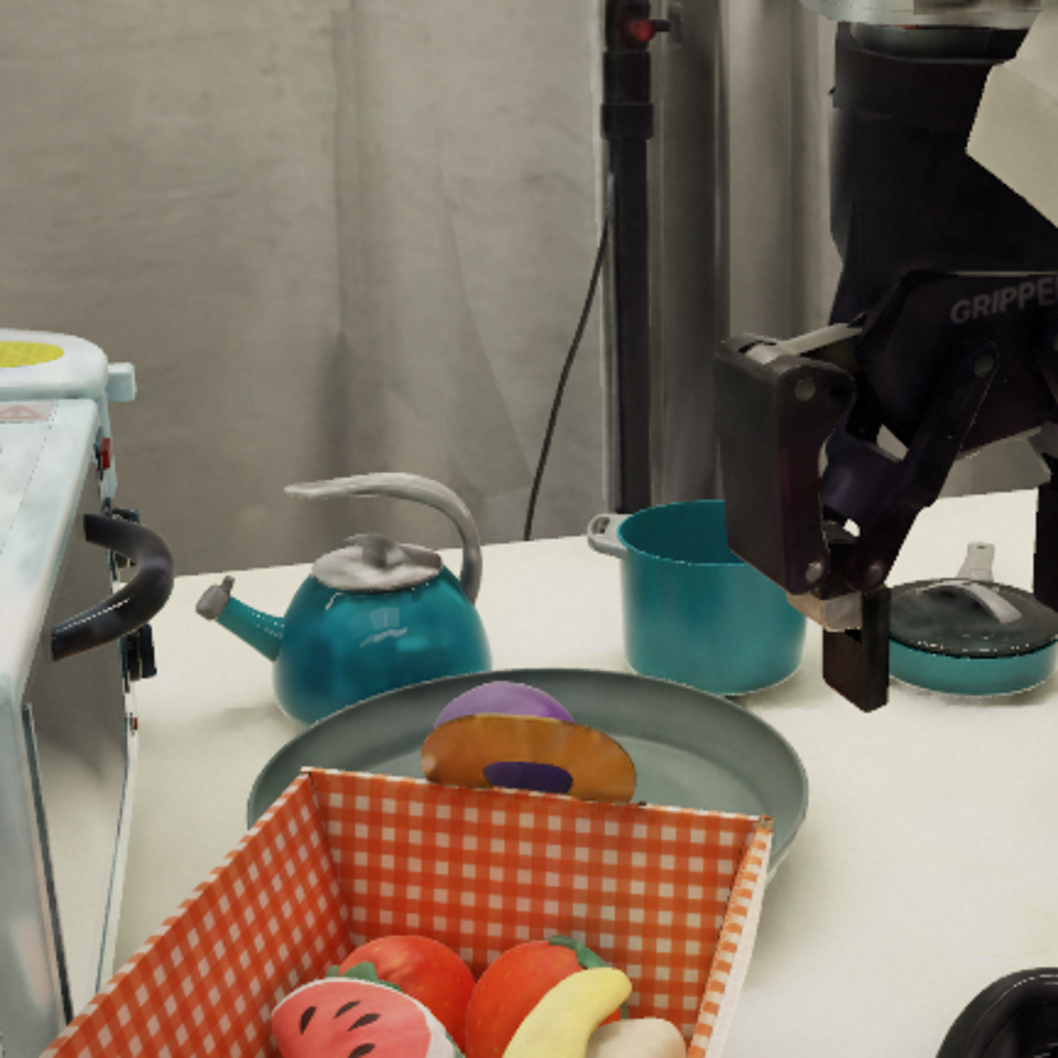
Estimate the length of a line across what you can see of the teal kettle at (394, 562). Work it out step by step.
Physical size ~ 6.8 cm
Edges: (316, 562), (443, 562)
Apparent size = 443 - 316 = 127 px
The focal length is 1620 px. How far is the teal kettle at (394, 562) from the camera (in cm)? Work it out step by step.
Depth = focal length * physical size / apparent size = 1620 * 6.8 / 127 = 86.7 cm
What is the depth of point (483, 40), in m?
1.481
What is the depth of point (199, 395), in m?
1.493
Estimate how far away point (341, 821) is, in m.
0.604
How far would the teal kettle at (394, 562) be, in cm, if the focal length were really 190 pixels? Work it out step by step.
Depth = focal length * physical size / apparent size = 190 * 6.8 / 127 = 10.2 cm
